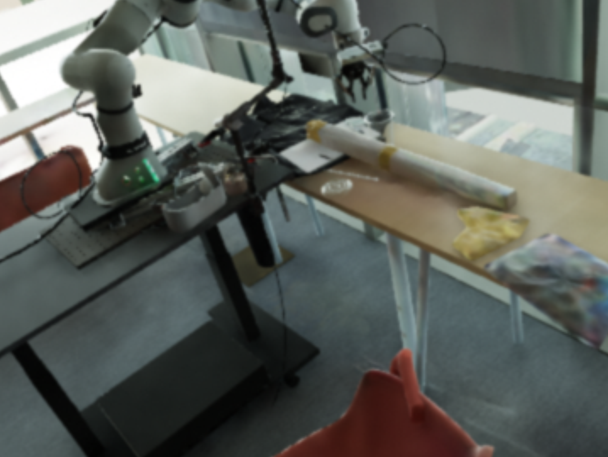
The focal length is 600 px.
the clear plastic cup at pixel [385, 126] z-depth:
1.88 m
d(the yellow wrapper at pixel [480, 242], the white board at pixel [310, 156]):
0.75 m
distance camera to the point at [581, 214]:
1.46 m
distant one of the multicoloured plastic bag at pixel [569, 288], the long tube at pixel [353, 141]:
the long tube
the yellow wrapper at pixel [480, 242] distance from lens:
1.45 m
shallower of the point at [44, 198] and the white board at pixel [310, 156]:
the white board at pixel [310, 156]
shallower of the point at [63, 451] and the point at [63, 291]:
the point at [63, 291]
